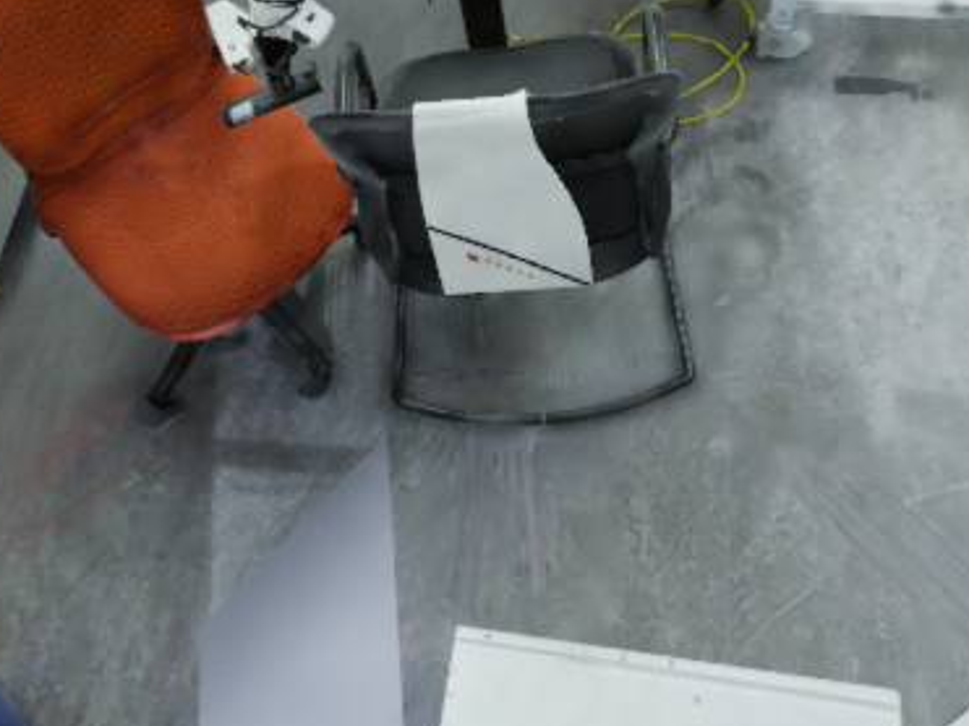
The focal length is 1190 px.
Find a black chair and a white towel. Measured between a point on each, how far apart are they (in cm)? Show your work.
Black chair: at (633, 131), depth ≈ 189.7 cm
White towel: at (515, 207), depth ≈ 177.8 cm
Difference in the image plane ≈ 23.8 cm
Depth difference = 189.7 − 177.8 = 11.9 cm
Total distance = √(difference in the image plane² + depth difference²) = √(23.8² + 11.9²) = 26.6 cm
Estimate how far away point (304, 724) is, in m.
2.183
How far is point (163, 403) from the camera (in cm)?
256.1
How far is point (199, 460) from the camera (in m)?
2.516
